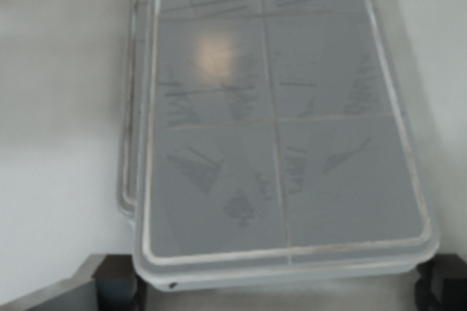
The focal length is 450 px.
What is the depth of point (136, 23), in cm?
17.0
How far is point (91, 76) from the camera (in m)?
0.186
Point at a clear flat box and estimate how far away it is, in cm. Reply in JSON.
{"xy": [229, 113], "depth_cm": 12.9}
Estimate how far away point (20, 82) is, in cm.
18.4
